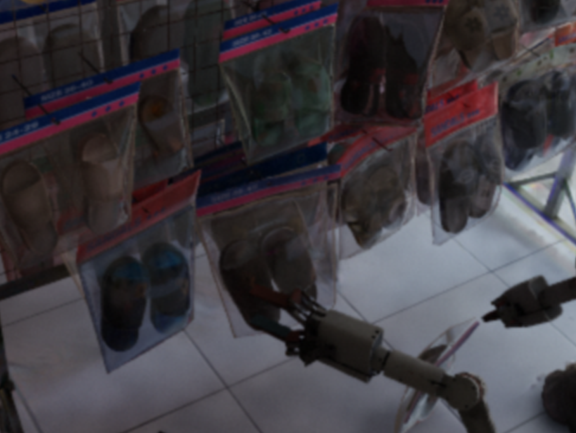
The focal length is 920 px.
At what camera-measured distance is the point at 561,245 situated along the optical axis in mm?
2525

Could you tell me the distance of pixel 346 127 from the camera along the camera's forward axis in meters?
1.72

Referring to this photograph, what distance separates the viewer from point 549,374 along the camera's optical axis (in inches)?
82.40

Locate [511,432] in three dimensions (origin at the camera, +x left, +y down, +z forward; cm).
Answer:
(-48.8, 47.2, 200.6)

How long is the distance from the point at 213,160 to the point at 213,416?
0.62m

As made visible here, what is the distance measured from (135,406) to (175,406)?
86 millimetres

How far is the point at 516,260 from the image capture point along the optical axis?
2456mm

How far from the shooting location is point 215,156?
1642mm

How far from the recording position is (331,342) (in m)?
1.27

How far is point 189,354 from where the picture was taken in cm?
209.0

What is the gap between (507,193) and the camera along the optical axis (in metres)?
2.69

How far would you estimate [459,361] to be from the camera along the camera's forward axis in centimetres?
215.5

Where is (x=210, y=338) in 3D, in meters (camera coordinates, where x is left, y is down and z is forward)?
(0.182, 0.286, 2.133)

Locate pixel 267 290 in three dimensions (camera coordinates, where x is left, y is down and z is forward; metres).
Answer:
(0.030, 0.106, 1.317)

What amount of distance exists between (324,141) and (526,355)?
84.3cm
